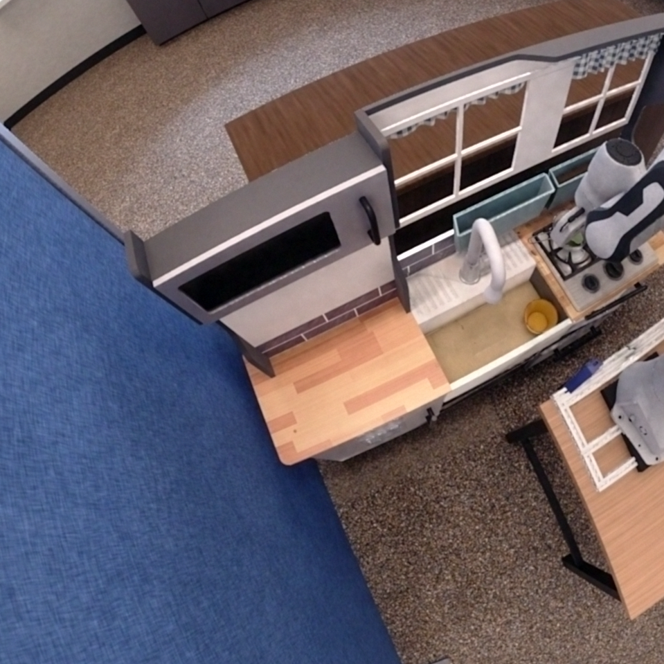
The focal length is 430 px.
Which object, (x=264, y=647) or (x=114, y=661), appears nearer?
(x=114, y=661)

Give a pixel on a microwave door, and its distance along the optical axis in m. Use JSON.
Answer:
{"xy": [326, 239], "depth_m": 0.574}

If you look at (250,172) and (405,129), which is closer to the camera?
(405,129)

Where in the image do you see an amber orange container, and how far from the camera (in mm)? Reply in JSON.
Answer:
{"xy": [541, 317], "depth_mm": 961}

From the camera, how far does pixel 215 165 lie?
191.7cm

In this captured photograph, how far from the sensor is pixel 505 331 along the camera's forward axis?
97.6cm

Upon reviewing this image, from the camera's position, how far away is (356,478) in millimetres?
1356

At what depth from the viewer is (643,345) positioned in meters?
0.784

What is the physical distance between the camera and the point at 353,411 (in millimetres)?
898

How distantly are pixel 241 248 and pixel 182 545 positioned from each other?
0.373 metres

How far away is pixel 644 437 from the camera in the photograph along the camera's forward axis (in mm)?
707

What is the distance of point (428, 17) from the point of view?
2.012 m

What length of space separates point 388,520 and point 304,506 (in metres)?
0.421

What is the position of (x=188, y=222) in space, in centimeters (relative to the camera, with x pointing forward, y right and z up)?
(52.1, -18.5, 14.2)

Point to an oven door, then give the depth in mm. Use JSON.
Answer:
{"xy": [572, 337], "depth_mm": 1192}

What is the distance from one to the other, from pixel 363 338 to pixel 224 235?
1.652 ft

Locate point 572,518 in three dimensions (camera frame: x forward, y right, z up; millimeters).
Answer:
(1165, 791, -611)

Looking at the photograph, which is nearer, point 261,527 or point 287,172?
point 287,172

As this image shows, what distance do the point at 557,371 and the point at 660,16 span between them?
1119 mm

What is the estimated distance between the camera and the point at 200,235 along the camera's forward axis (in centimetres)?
51.0

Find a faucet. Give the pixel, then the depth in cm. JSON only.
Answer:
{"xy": [485, 229], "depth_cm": 70.2}
